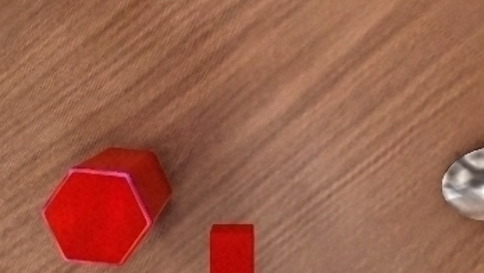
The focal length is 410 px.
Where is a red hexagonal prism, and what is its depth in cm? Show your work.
Position in the image: (124, 184)
Opposite edges: (65, 260), (144, 150)
Span in pixels = sqrt((144 - 65)^2 + (260 - 150)^2) = 135 px
True span ≈ 5.2 cm
Distance from the camera = focal length * true span / span in pixels = 410 * 5.2 / 135 = 15.8 cm
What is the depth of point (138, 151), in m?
0.187
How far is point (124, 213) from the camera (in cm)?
15.2
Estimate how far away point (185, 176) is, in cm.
19.2
